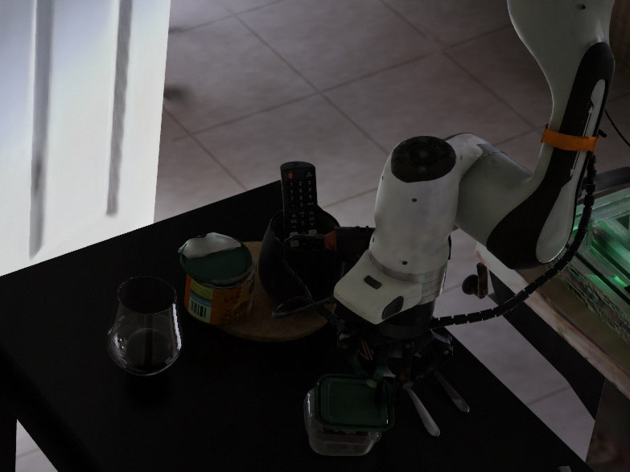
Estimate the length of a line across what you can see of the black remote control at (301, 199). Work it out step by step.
Physical span: about 4.3 cm
Edge pixels: (283, 201), (316, 198)
Span in the image = sqrt((316 - 283)^2 + (201 - 198)^2) = 33 px
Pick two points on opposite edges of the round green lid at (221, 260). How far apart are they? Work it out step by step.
Physical span: about 9.0 cm
Edge pixels: (182, 267), (251, 256)
Span in the image = sqrt((251 - 182)^2 + (267 - 256)^2) = 70 px
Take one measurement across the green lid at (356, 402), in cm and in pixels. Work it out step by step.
Physical span: about 9.2 cm
Edge pixels: (314, 400), (393, 405)
Span in the image = sqrt((393 - 314)^2 + (405 - 400)^2) = 79 px
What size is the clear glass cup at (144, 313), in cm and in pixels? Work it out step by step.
Physical span: about 11.8 cm
Edge pixels: (144, 276), (144, 376)
Span in the image = 376 - 276 = 100 px
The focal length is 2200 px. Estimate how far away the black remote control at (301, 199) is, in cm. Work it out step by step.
Distance from the camera = focal length * physical span / span in the image = 2200 * 4.3 / 33 = 286.7 cm
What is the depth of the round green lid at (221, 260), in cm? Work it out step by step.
Distance from the camera = focal length * physical span / span in the image = 2200 * 9.0 / 70 = 282.9 cm
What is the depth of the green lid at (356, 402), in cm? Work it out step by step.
Distance from the camera = focal length * physical span / span in the image = 2200 * 9.2 / 79 = 256.2 cm
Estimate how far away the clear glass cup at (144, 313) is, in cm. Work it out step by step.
Distance from the camera = focal length * physical span / span in the image = 2200 * 11.8 / 100 = 259.6 cm
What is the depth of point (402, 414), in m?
2.609
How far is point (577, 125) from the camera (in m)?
2.316
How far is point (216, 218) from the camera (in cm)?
287.0
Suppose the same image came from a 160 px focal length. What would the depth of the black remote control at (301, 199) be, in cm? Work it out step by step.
Distance from the camera = focal length * physical span / span in the image = 160 * 4.3 / 33 = 20.8 cm
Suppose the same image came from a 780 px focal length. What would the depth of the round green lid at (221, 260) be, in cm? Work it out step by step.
Distance from the camera = focal length * physical span / span in the image = 780 * 9.0 / 70 = 100.3 cm
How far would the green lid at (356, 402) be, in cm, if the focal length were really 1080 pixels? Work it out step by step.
Distance from the camera = focal length * physical span / span in the image = 1080 * 9.2 / 79 = 125.8 cm
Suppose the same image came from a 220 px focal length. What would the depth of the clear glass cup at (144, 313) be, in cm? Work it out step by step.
Distance from the camera = focal length * physical span / span in the image = 220 * 11.8 / 100 = 26.0 cm
